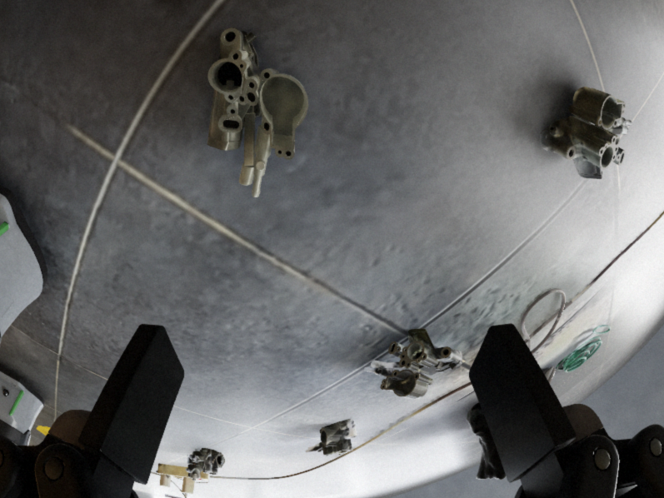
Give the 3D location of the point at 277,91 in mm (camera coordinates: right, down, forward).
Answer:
(-35, -104, 174)

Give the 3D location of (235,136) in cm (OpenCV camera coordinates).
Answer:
(-6.3, -7.3, 17.7)

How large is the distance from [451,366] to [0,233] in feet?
1.803

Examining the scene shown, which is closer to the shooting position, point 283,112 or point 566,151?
point 283,112

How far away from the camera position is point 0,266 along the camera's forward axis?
0.155 m

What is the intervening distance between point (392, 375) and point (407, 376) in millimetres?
26

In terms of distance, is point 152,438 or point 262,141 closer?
point 152,438

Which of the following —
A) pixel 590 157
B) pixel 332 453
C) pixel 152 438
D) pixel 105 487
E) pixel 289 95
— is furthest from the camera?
pixel 332 453

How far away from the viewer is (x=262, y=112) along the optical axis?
0.533ft

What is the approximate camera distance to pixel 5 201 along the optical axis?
0.159 m

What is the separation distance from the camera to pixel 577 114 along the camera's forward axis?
21.5 centimetres

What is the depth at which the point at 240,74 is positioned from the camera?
151 mm

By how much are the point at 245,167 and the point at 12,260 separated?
0.878 ft

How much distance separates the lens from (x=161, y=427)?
0.058 metres

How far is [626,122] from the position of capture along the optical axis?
0.647 feet

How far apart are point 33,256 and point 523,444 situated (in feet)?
1.282

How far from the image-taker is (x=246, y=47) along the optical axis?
158 mm

